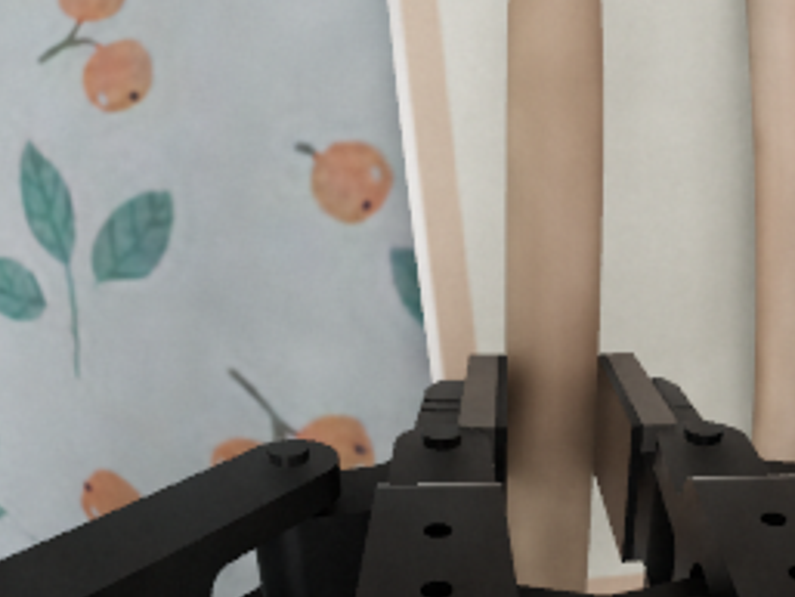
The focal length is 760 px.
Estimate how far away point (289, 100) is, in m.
0.199
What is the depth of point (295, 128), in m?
0.200
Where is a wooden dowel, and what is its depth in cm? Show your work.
Location: (552, 496)
Edge pixels: (504, 159), (603, 159)
Apparent span = 603 - 504 = 99 px
Real span ~ 1.6 cm
Depth = focal length * real span / apparent span = 760 * 1.6 / 99 = 12.3 cm
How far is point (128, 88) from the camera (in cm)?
19.8
